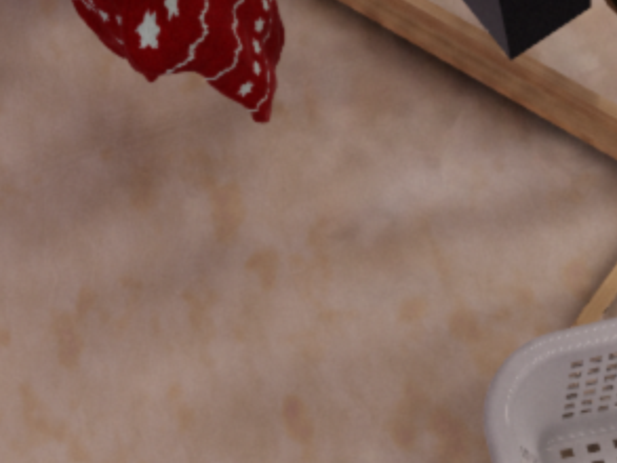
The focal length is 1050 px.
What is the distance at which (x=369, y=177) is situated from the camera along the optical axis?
28.69 inches

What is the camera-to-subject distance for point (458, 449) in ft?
2.17

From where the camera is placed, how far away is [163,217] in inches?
28.86

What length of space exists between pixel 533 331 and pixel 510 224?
7.4cm

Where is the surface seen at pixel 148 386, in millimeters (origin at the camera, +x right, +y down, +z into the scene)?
(-107, 103, 693)

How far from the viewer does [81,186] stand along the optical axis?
748 millimetres

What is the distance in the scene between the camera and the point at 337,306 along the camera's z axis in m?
0.70

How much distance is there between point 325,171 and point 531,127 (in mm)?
143

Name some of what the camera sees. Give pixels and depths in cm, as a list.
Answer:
- red patterned sock [173, 17]: 48.5 cm

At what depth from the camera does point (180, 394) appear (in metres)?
0.69

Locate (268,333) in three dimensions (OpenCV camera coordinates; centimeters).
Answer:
(-2.7, 6.8, 69.7)

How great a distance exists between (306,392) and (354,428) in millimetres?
39

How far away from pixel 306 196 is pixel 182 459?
19.7 cm

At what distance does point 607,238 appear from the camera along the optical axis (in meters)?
0.70

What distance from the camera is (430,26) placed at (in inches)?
28.54
